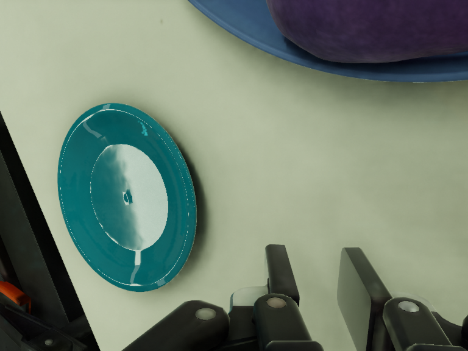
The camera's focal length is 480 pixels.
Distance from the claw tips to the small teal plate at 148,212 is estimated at 105 millimetres.
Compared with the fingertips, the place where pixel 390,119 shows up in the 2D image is higher.
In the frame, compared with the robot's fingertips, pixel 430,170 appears higher.
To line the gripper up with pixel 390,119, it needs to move 32 millimetres to the right.
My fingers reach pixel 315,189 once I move 8 millimetres to the right, 17 millimetres up and 39 millimetres forward.
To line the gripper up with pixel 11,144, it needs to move 209 millimetres to the left.
